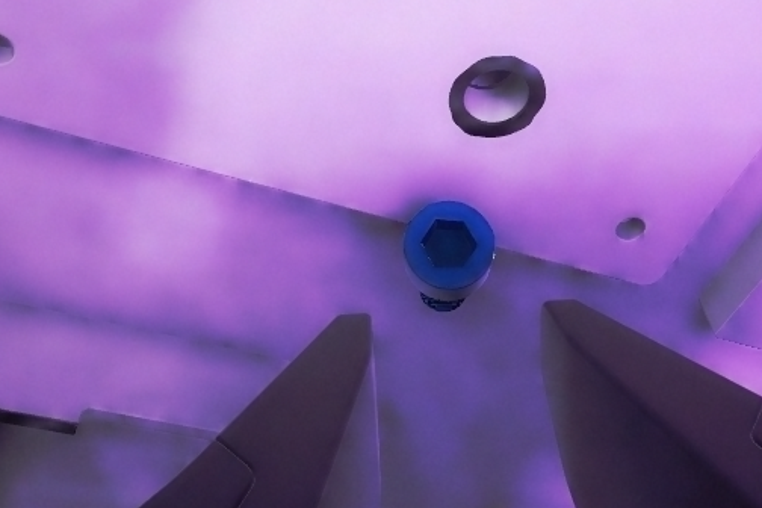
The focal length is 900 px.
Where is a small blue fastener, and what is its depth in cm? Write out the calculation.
Location: (443, 263)
Opposite edges: (414, 215), (479, 287)
Apparent size = √((479 − 414)² + (287 − 215)²) = 97 px
Real size ≈ 1.3 cm
Distance from the camera = focal length × real size ÷ apparent size = 900 × 1.3 ÷ 97 = 12.1 cm
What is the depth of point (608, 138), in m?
0.123
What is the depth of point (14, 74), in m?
0.111
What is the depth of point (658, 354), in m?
0.087
